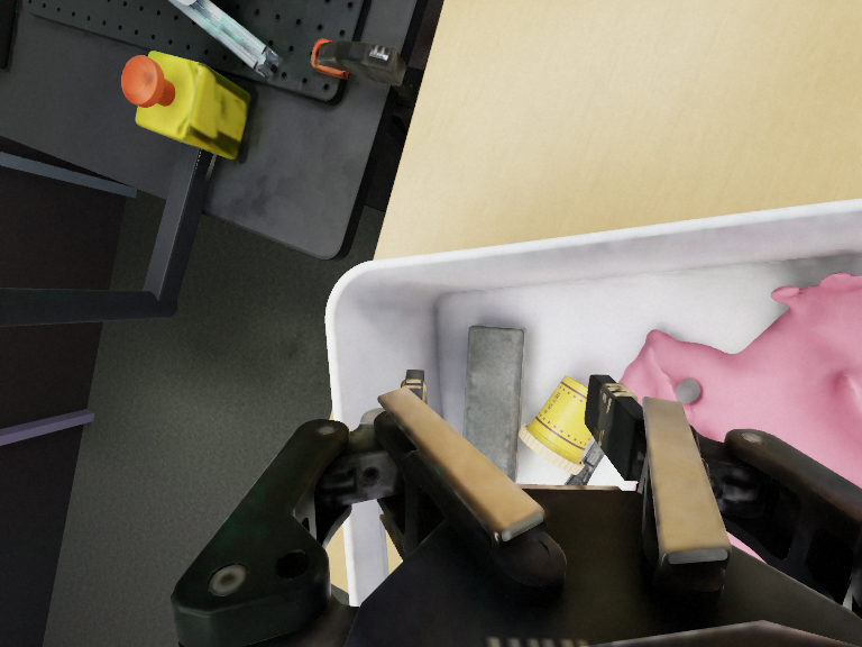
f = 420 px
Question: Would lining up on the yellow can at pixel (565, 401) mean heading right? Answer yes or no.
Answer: yes

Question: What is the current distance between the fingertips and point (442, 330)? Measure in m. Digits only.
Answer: 0.188

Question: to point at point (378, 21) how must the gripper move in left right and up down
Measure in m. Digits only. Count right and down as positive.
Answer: (-0.083, -0.240)

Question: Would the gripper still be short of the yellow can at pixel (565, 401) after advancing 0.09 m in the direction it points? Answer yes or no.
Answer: yes

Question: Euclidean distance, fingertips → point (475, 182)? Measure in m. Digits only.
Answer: 0.225

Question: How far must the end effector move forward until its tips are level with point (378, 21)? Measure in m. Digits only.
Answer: 0.314

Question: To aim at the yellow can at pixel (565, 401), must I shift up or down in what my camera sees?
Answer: down

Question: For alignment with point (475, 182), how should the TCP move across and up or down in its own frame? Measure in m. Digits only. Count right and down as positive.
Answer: (0.005, -0.089)

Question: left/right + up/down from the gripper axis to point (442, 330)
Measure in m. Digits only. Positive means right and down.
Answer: (-0.021, 0.031)

